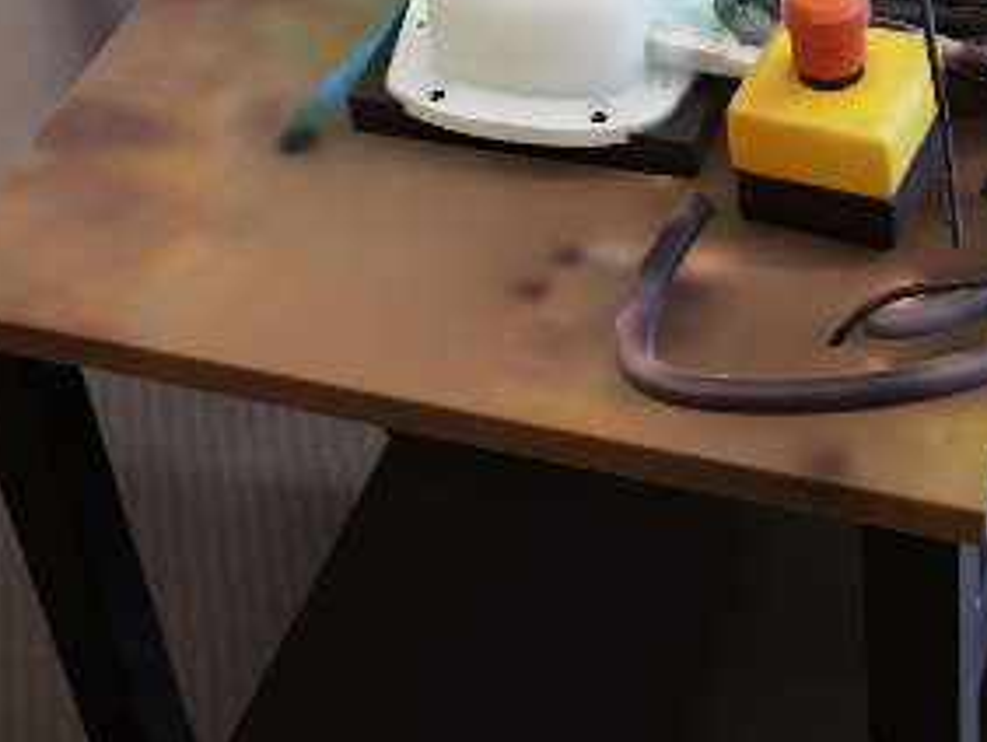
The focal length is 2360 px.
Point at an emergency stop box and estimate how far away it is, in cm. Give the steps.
Location: (852, 113)
Opposite edges: (786, 230), (882, 31)
Size in pixels = √((882 - 786)² + (230 - 31)²) = 221 px
Physical size ≈ 9.6 cm
Distance = focal length × physical size / size in pixels = 2360 × 9.6 / 221 = 102.5 cm
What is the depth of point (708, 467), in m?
0.94
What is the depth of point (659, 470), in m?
0.95
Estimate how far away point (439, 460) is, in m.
1.48
